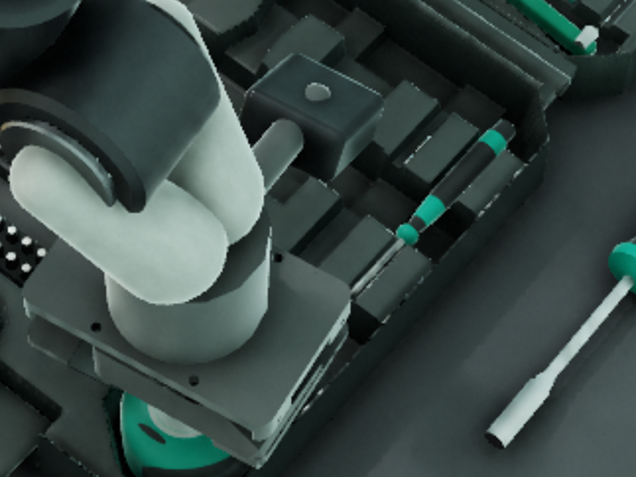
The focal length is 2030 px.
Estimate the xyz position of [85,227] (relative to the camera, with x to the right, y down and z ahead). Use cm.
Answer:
(-7.2, -0.3, 63.1)

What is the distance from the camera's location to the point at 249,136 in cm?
75.2

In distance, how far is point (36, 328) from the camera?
745 mm

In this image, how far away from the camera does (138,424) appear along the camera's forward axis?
2.610 feet

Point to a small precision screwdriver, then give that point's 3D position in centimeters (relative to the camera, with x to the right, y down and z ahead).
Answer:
(453,186), at (5.8, -2.2, 86.7)

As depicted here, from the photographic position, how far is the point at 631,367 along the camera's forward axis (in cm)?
86.3

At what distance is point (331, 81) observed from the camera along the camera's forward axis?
763 mm

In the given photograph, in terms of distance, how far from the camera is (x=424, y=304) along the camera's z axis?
858 mm

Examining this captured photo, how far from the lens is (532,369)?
0.860 meters

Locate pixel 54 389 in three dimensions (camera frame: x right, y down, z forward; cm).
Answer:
(-10.5, 6.0, 81.1)

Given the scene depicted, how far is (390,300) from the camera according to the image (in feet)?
2.750
